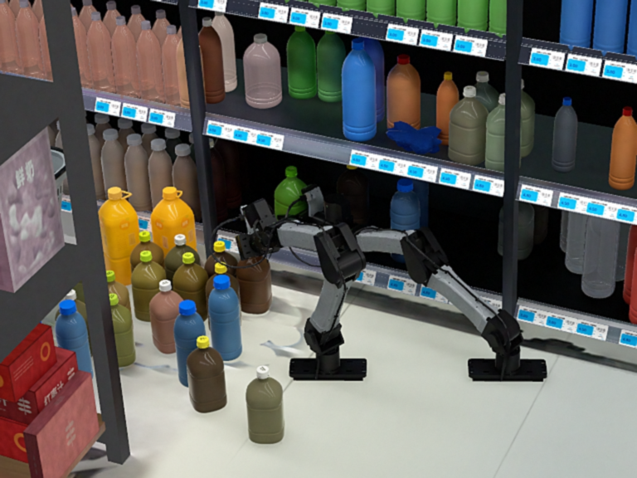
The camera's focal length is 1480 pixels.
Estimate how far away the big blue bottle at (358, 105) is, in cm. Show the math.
Physical size ≈ 24.7 cm
Edges: (358, 50), (359, 141)
Size in pixels = √((359 − 358)² + (141 − 50)²) = 91 px
Distance from the camera = focal length × physical size ÷ size in pixels = 1480 × 24.7 ÷ 91 = 401.7 cm
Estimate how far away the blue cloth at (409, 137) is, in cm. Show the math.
Physical size ≈ 14.4 cm
Edges: (386, 134), (442, 142)
Size in pixels = √((442 − 386)² + (142 − 134)²) = 57 px
Distance from the camera = focal length × physical size ÷ size in pixels = 1480 × 14.4 ÷ 57 = 373.9 cm
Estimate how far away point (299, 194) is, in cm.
407.8
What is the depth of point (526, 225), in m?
3.977
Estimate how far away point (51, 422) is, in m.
3.245
